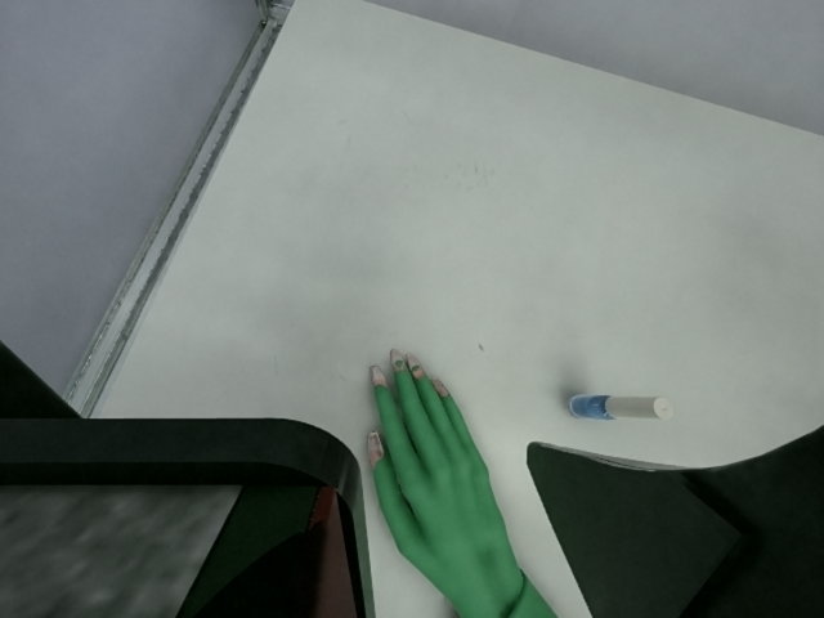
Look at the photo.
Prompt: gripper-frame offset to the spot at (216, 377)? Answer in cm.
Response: left: 16.8 cm / down: 6.4 cm / forward: 11.4 cm

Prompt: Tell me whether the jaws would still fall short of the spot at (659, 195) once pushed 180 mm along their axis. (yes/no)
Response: yes

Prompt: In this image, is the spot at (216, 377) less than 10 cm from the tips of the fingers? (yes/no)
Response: no

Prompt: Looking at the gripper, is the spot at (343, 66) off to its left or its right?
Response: left

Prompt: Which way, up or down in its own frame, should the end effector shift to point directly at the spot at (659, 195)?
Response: up

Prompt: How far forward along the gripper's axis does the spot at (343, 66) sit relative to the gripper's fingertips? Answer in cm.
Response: about 37.9 cm

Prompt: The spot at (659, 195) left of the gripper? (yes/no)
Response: no

